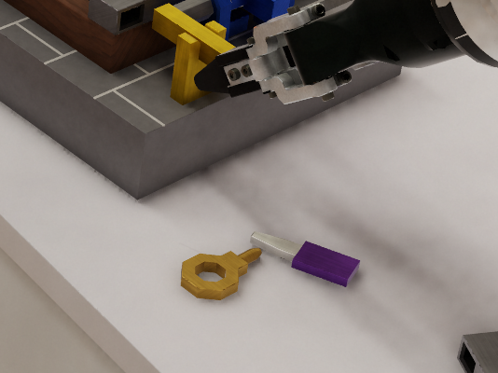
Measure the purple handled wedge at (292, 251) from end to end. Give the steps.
True span ≈ 5.3 cm
Edges: (251, 236), (354, 274)
Span in the image = √((354 − 251)² + (274 − 236)²) = 110 px
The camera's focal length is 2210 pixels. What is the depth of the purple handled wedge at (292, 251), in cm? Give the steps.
Depth = focal length × true span ÷ span in the image = 2210 × 5.3 ÷ 110 = 106.5 cm
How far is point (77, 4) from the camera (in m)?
1.069
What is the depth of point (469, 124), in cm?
114.7
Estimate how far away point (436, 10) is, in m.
0.878
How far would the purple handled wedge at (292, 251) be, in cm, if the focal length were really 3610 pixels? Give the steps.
Depth = focal length × true span ÷ span in the image = 3610 × 5.3 ÷ 110 = 173.9 cm
